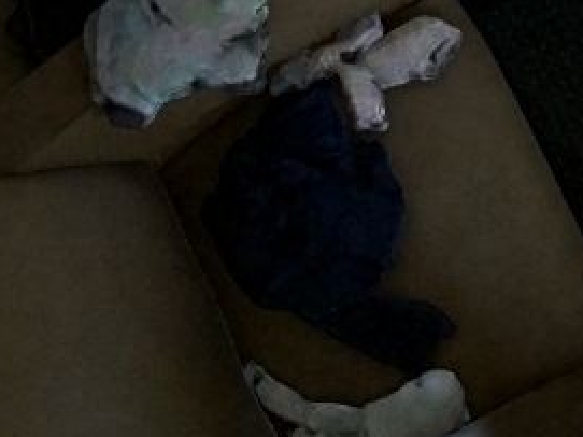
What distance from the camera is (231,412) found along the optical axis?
36.40 inches

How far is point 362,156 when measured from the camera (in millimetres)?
877

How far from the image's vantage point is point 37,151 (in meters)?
0.86

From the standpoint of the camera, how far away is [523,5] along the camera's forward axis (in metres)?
1.26

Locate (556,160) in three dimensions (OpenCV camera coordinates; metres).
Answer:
(0.496, -0.115, 1.237)

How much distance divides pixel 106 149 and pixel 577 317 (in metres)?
0.67

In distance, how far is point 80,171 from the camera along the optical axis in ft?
3.10

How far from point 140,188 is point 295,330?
12.09 inches

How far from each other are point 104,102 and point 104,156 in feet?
0.62

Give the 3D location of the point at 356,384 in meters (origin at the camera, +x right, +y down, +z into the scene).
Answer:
(0.087, 0.230, 0.940)

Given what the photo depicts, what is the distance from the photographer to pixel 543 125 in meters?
1.25

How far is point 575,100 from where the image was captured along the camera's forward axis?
4.004 ft

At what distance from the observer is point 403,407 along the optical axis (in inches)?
34.80

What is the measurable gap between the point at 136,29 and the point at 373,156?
329 millimetres
